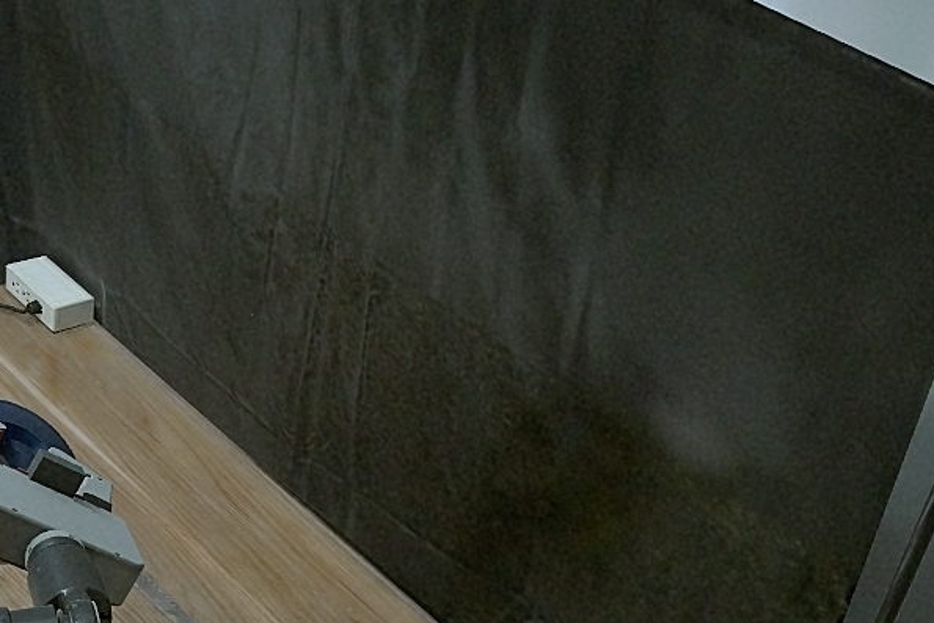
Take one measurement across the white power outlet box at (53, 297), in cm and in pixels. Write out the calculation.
True size: about 14.7 cm
Edge pixels: (15, 263), (83, 324)
Size in pixels = sqrt((83 - 15)^2 + (324 - 263)^2) = 91 px
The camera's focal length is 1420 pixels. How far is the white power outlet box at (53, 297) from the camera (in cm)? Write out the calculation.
Distance from the camera = focal length * true size / size in pixels = 1420 * 14.7 / 91 = 229.4 cm
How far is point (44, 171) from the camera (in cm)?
215.7
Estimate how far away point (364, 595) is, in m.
1.843
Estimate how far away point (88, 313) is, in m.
2.182
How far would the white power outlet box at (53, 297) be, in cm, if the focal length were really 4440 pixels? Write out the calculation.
Distance from the camera = focal length * true size / size in pixels = 4440 * 14.7 / 91 = 717.2 cm
